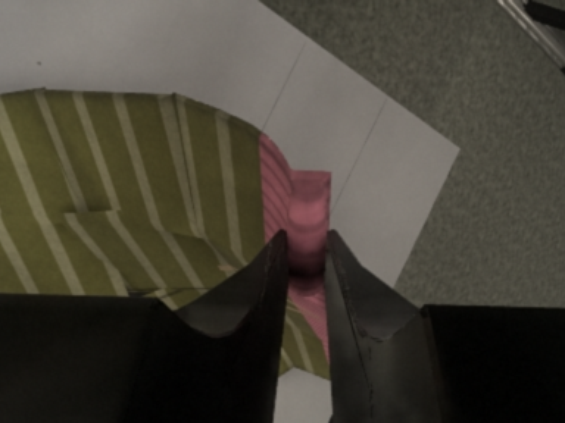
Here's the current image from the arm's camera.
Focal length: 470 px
Prompt: What's the camera depth reading for pixel (158, 197)? Say it as you would aloud.
Response: Two hundred forty-one millimetres

Prompt: What is the depth value of pixel (175, 65)? Say it as you would aloud.
Response: Three hundred twenty-two millimetres

Prompt: How much distance lies between pixel (158, 197) and pixel (546, 129), point to point? Say it as you would aloud.
Response: One thousand four hundred seventy-three millimetres

Prompt: Next: depth of pixel (414, 301) minus depth of pixel (398, 112). Say it as you would aloud.
Response: Nine hundred thirteen millimetres

